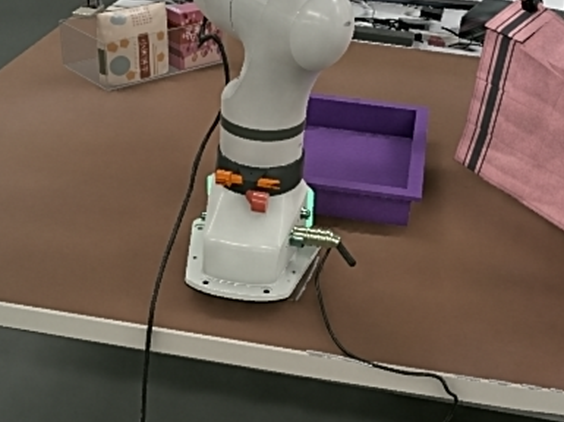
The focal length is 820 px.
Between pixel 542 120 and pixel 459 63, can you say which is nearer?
pixel 542 120

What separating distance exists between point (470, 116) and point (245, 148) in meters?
0.527

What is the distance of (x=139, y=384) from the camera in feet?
6.456

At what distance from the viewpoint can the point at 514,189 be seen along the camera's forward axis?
1347 mm

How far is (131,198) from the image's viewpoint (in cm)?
129.7

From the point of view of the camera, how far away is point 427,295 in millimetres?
1108

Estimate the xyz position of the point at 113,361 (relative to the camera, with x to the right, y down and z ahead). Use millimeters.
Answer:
(-420, 375, 2037)

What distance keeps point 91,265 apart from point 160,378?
36.30 inches

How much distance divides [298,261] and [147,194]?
32.9 cm

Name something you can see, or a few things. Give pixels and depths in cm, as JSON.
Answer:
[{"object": "clear container", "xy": [156, 56], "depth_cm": 171.5}, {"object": "pale biscuit bag", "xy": [156, 21], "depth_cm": 169.6}]

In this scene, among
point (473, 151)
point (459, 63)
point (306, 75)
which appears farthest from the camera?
point (459, 63)

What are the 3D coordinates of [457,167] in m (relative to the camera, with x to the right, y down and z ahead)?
(0.314, -0.077, 1.451)

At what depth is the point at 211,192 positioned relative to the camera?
1097mm

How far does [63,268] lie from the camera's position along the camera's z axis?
3.678 ft

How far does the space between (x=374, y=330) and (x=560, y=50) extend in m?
0.557

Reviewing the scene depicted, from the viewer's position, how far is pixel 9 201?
1.271 meters

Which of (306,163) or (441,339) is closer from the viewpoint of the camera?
(441,339)

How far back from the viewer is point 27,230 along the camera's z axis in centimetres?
120.0
